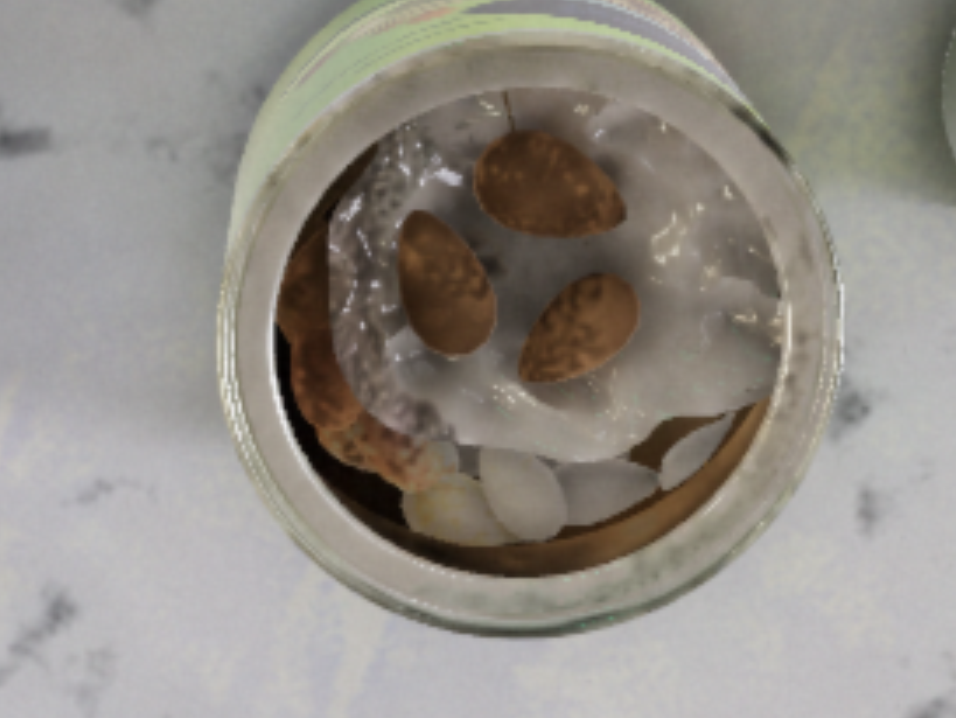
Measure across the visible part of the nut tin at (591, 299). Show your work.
Real size ≈ 8.5 cm
Opposite edges: (217, 299), (843, 299)
Size in pixels = 843 - 217 = 626 px
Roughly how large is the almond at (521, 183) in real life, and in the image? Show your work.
Real size ≈ 2.0 cm
Opposite edges: (472, 183), (611, 183)
Size in pixels = 611 - 472 = 139 px
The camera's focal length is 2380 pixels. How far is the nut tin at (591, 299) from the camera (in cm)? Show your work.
Distance from the camera = focal length × real size / size in pixels = 2380 × 8.5 / 626 = 32.3 cm
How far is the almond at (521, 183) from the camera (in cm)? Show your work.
Distance from the camera = focal length × real size / size in pixels = 2380 × 2.0 / 139 = 34.2 cm
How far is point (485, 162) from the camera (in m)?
0.335
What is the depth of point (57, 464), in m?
0.399
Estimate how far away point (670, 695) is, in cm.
41.9
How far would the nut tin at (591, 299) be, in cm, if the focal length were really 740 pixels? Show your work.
Distance from the camera = focal length × real size / size in pixels = 740 × 8.5 / 626 = 10.0 cm
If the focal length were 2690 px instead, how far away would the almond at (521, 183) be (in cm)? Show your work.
Distance from the camera = focal length × real size / size in pixels = 2690 × 2.0 / 139 = 38.7 cm
